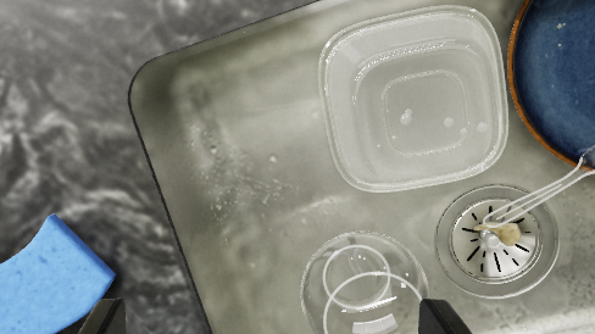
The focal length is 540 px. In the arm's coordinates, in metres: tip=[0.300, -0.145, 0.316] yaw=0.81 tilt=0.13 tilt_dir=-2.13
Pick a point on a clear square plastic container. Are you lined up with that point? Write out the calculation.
Clear square plastic container: at (412, 100)
Where the gripper would land: (311, 120)
Error right in the image: about 0.086 m
Error up in the image: about 0.025 m
Image right, in the arm's axes = (cos(yaw), sin(yaw)) = (cos(0.81), sin(0.81)) = (0.689, 0.724)
Image up, in the arm's axes = (-sin(yaw), cos(yaw)) = (-0.724, 0.689)
Move = error right * image right + error up * image up = 0.086 * (0.689, 0.724) + 0.025 * (-0.724, 0.689) = (0.041, 0.079) m
Target = tip + move = (0.300, -0.145) + (0.041, 0.079) = (0.341, -0.066) m
Length of the move = sqrt(0.041^2 + 0.079^2) = 0.089 m
Lined up (within 0.02 m)? 0.089 >= 0.02, so no
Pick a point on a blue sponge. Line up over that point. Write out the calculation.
Blue sponge: at (7, 319)
Where the gripper would land: (311, 120)
Error right in the image: about -0.220 m
Error up in the image: about -0.132 m
Image right, in the arm's axes = (cos(yaw), sin(yaw)) = (cos(0.81), sin(0.81)) = (0.689, 0.724)
Image up, in the arm's axes = (-sin(yaw), cos(yaw)) = (-0.724, 0.689)
Move = error right * image right + error up * image up = -0.220 * (0.689, 0.724) + (-0.132) * (-0.724, 0.689) = (-0.056, -0.250) m
Target = tip + move = (0.300, -0.145) + (-0.056, -0.250) = (0.244, -0.395) m
Length of the move = sqrt((-0.056)^2 + (-0.250)^2) = 0.256 m
Lined up to begin with (within 0.02 m)? 0.256 >= 0.02, so no
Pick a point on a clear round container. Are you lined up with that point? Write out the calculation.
Clear round container: at (354, 289)
Where the gripper would land: (311, 120)
Error right in the image: about 0.047 m
Error up in the image: about -0.174 m
Image right, in the arm's axes = (cos(yaw), sin(yaw)) = (cos(0.81), sin(0.81)) = (0.689, 0.724)
Image up, in the arm's axes = (-sin(yaw), cos(yaw)) = (-0.724, 0.689)
Move = error right * image right + error up * image up = 0.047 * (0.689, 0.724) + (-0.174) * (-0.724, 0.689) = (0.158, -0.086) m
Target = tip + move = (0.300, -0.145) + (0.158, -0.086) = (0.458, -0.231) m
Length of the move = sqrt(0.158^2 + (-0.086)^2) = 0.180 m
Lined up (within 0.02 m)? 0.180 >= 0.02, so no
